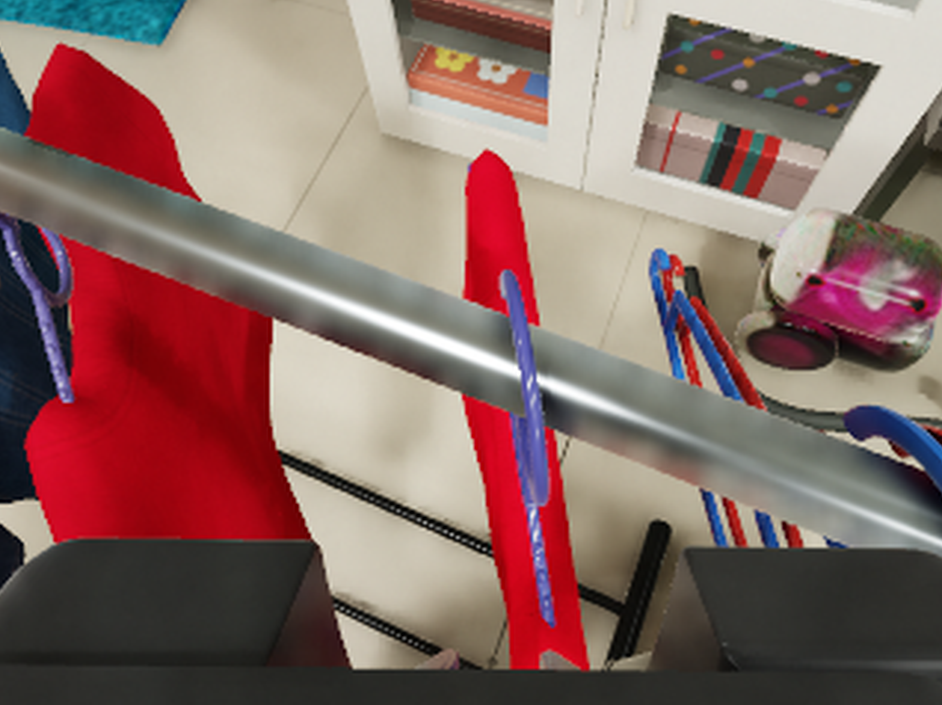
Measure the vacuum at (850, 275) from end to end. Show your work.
Actual span ~ 22.9 cm
Opposite edges: (826, 367), (865, 219)
Span in the image = sqrt((865 - 826)**2 + (367 - 219)**2) = 153 px
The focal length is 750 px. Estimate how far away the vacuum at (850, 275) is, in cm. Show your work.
Distance = focal length * actual span / span in the image = 750 * 22.9 / 153 = 112.3 cm
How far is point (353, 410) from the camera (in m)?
1.181
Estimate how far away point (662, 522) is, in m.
1.070
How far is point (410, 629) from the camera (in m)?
1.044
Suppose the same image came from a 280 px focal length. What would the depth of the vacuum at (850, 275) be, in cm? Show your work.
Distance = focal length * actual span / span in the image = 280 * 22.9 / 153 = 41.9 cm
